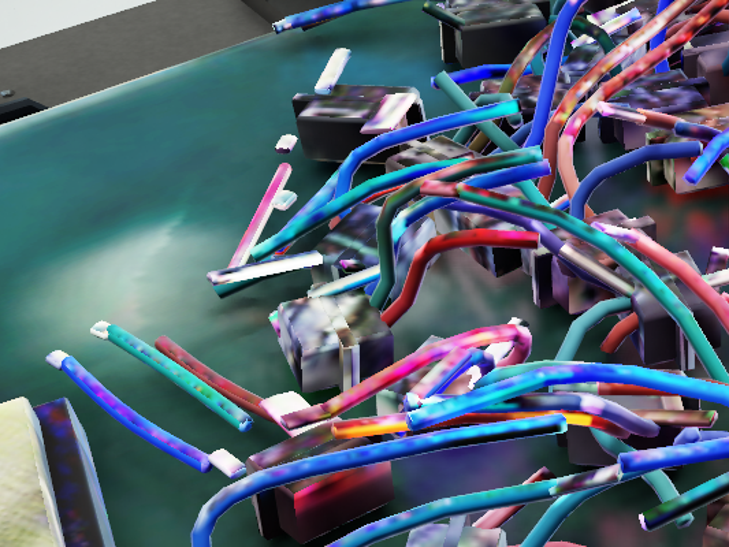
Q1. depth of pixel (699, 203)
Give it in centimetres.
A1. Judging by eye, pixel (699, 203) is 55.8 centimeters from the camera.

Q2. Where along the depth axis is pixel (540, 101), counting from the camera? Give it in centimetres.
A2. Pixel (540, 101) sits 54.6 centimeters from the camera.

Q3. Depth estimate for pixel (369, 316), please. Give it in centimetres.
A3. The range from the camera to pixel (369, 316) is 50.6 centimeters.

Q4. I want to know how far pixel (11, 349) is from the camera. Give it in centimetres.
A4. In this image, the depth of pixel (11, 349) is roughly 53.2 centimeters.

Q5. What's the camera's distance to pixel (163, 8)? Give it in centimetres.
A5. In this image, the depth of pixel (163, 8) is roughly 155.3 centimeters.

